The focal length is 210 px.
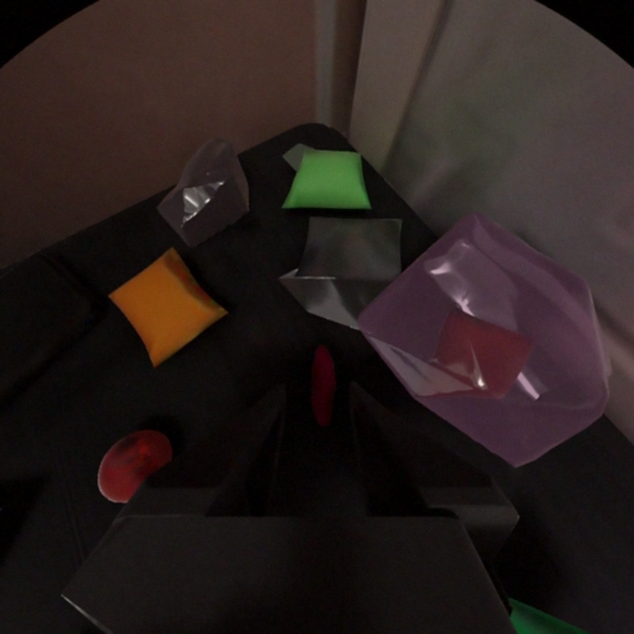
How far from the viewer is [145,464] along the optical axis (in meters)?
0.110

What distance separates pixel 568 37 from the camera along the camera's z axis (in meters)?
0.080

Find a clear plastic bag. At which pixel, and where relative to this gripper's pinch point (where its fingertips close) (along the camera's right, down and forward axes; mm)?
(222, 192), offset (-67, -131, 25)

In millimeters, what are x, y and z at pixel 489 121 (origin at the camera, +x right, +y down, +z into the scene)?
(92, -105, 111)

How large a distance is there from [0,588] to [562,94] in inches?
14.73

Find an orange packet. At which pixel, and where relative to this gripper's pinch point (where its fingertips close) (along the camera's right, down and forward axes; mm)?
(177, 307), offset (-89, -49, 10)

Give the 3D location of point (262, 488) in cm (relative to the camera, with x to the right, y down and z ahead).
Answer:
(-2.3, 7.1, 8.7)

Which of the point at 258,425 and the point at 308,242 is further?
the point at 308,242

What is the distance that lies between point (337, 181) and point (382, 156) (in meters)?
0.059

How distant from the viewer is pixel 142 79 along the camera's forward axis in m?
0.133

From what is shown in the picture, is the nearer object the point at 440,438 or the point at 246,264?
the point at 440,438

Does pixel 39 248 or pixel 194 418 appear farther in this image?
pixel 39 248

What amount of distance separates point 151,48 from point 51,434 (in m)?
0.251

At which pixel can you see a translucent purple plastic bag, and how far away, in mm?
(538, 375), 101 mm

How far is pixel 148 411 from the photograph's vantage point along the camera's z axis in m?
0.139

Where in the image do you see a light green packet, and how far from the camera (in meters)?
(317, 172), 0.154 meters

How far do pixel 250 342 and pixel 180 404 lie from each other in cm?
6.0

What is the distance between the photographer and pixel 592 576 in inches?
4.48

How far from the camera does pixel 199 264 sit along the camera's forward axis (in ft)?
0.547

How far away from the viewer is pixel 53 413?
0.459ft

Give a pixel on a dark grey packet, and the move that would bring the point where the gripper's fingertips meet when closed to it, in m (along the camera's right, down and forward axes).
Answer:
(338,292), offset (0.015, -0.061, 0.029)

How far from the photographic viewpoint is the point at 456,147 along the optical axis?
0.131 metres
